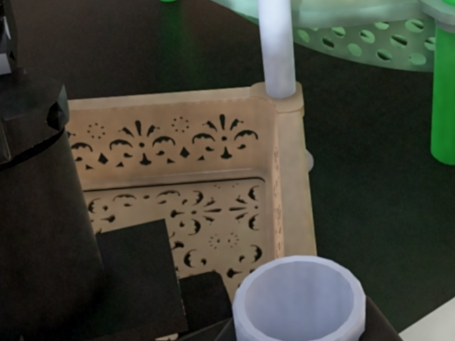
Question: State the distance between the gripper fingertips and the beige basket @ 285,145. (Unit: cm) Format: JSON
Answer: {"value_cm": 26.0}

